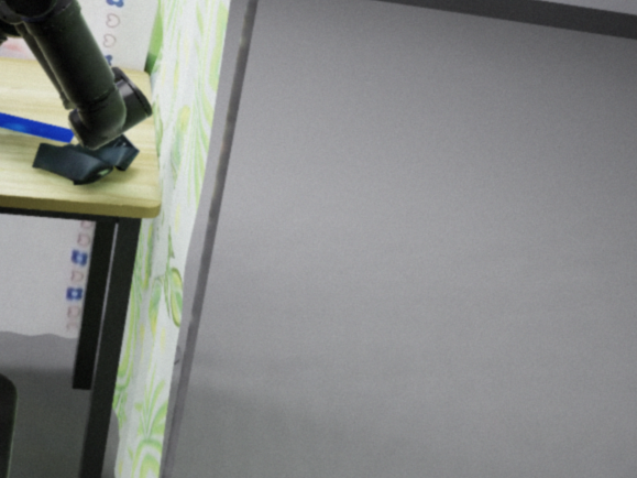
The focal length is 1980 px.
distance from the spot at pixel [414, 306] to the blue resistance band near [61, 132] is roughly one hundred thirty-four centimetres
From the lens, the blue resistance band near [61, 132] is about three hundred sixty-three centimetres away.
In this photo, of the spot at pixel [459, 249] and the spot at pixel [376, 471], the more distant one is the spot at pixel [459, 249].
